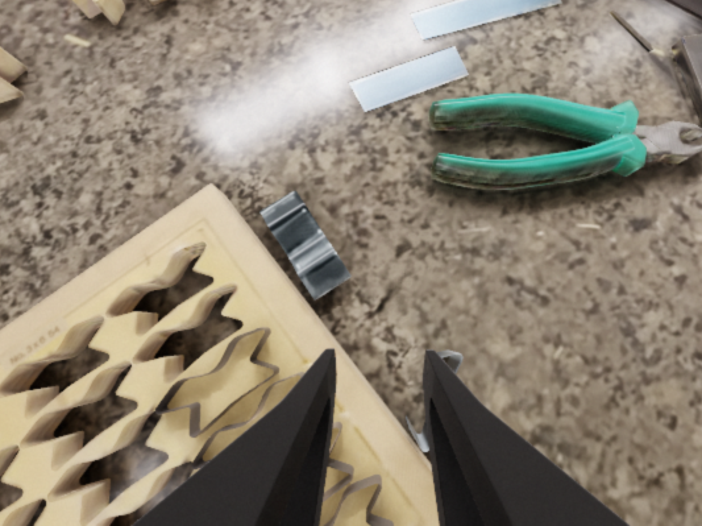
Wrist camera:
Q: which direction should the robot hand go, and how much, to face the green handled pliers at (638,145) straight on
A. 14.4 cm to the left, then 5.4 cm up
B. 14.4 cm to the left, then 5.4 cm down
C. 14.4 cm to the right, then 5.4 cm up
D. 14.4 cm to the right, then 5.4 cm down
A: C
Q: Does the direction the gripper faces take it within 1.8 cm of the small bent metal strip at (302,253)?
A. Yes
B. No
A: B
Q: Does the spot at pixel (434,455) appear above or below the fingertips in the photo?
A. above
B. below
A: B
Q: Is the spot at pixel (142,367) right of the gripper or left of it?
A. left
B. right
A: A
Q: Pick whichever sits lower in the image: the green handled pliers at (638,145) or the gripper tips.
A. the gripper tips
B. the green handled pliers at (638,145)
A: A
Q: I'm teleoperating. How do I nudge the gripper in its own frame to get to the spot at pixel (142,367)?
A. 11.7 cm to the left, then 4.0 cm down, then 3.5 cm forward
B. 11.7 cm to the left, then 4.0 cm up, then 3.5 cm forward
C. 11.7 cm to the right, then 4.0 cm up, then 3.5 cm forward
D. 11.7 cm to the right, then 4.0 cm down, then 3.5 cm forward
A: A
